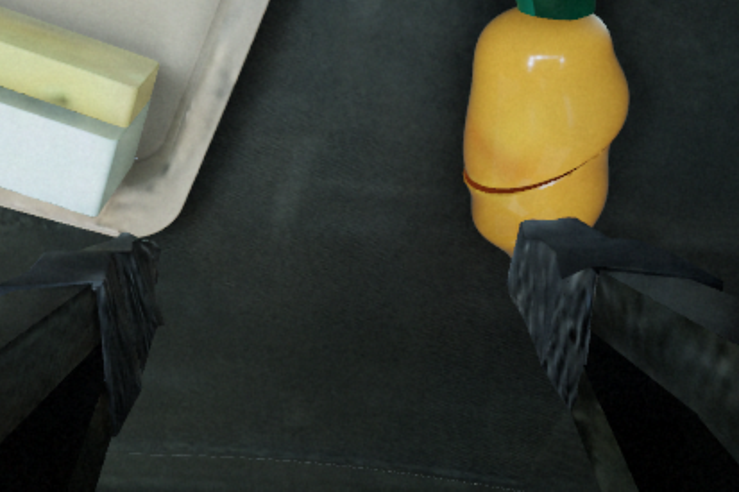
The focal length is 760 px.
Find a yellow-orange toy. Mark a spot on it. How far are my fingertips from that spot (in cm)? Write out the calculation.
Where the fingertips would meet: pixel (336, 254), depth ≈ 13.1 cm
Yellow-orange toy: pixel (560, 127), depth ≈ 16.8 cm
Forward = object depth − fingertip depth = 16.8 − 13.1 = 3.7 cm
Right of the fingertips ≈ 5.1 cm
Down from the fingertips ≈ -2.4 cm
Straight-line distance = √(forward² + right² + down²) = √(3.7² + 5.1² + (-2.4)²) = 6.7 cm
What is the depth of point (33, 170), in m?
0.180
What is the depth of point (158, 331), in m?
0.242
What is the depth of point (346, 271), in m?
0.229
